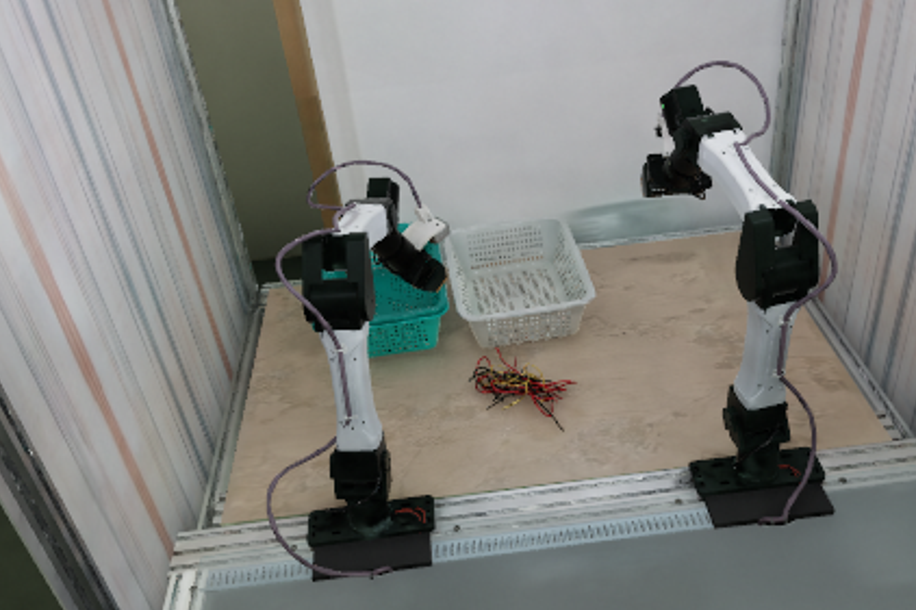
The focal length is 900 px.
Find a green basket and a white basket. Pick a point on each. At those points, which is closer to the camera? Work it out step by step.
Green basket: at (433, 331), depth ≈ 175.1 cm
White basket: at (456, 248), depth ≈ 196.0 cm
Compare the depths: 175.1 < 196.0
Closer to the camera: green basket
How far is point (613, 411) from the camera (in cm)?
159.7
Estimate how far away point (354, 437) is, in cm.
132.9
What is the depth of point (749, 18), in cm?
186.6
